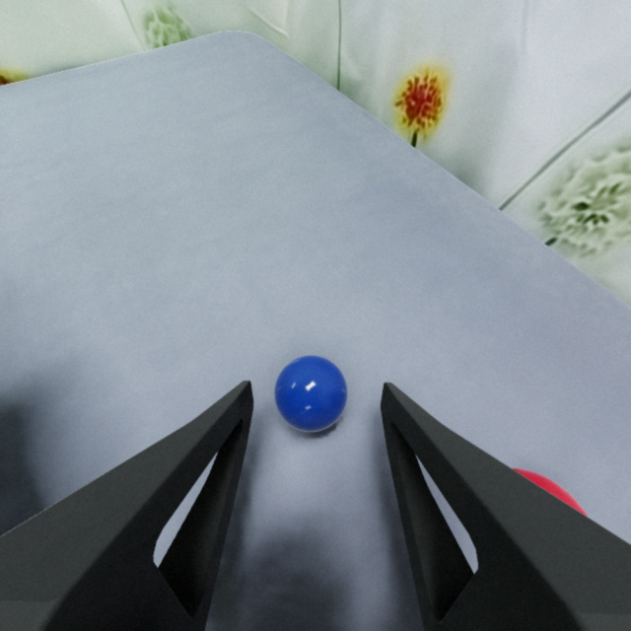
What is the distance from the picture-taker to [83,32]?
283mm

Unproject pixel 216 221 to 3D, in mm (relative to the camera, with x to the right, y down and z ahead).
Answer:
(-74, -70, 190)

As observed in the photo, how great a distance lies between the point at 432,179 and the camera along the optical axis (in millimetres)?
206

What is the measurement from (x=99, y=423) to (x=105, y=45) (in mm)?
432

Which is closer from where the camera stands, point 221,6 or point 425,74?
point 425,74

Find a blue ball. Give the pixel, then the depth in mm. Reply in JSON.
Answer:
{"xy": [305, 388], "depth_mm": 104}

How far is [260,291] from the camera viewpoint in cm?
16.4

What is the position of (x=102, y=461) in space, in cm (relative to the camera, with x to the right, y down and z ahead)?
(-10.4, 7.1, 12.4)

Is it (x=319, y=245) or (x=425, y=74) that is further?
(x=425, y=74)

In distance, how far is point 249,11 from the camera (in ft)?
1.119

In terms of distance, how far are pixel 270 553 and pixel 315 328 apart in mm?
105

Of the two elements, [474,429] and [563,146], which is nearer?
[474,429]

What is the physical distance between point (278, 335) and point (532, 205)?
229mm

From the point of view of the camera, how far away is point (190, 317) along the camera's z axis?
0.156 metres

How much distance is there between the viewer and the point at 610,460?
122mm

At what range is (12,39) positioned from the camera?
0.260 meters

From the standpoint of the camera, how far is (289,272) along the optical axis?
17.0cm

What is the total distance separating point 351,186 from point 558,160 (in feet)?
0.485
